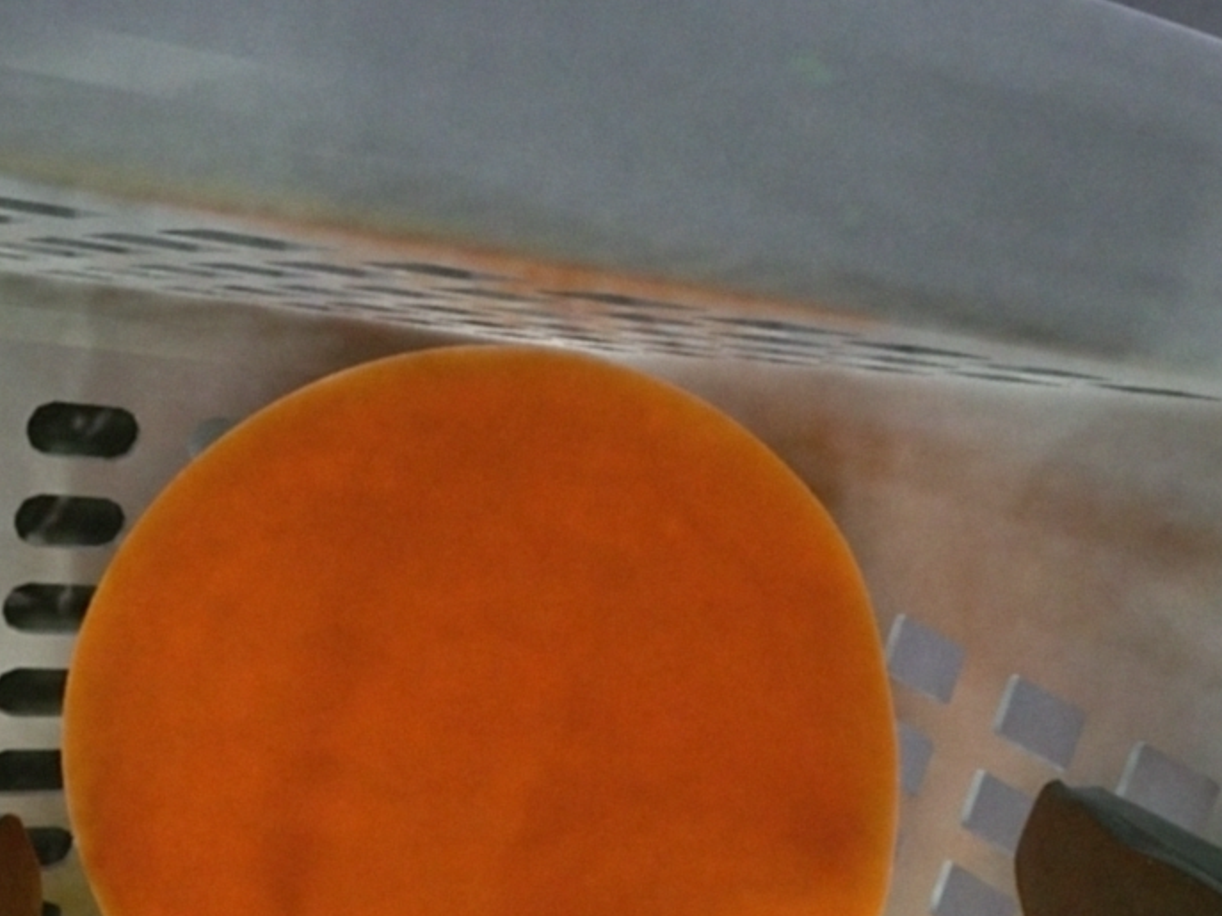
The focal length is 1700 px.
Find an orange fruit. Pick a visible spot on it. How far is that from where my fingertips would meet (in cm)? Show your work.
Where the fingertips would meet: at (534, 783), depth ≈ 14.2 cm
Orange fruit: at (475, 625), depth ≈ 12.7 cm
Ahead = object depth - fingertip depth = 12.7 - 14.2 = -1.5 cm
Right of the fingertips ≈ -0.4 cm
Down from the fingertips ≈ -1.3 cm
Distance = √(ahead² + right² + down²) = √((-1.5)² + (-0.4)² + (-1.3)²) = 2.0 cm
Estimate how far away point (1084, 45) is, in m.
0.074
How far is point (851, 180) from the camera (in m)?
0.071
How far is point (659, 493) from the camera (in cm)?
13.5
